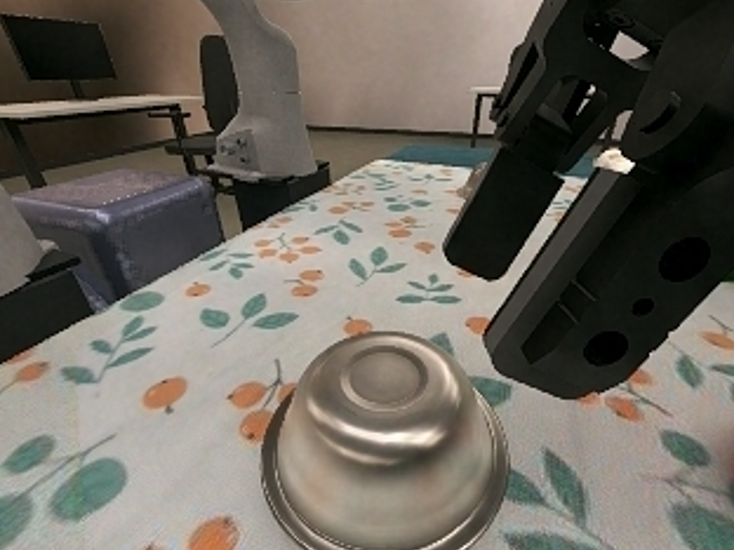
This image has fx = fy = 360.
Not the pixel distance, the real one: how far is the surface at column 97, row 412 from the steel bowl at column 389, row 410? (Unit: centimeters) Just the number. 18.4
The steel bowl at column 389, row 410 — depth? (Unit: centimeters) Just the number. 15.6
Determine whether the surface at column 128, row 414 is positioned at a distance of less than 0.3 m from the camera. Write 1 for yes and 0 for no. 1
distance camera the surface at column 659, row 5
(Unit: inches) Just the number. 2.7
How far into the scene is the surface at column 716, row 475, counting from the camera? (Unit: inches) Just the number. 6.5
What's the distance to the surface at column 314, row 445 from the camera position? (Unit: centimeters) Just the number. 15.2
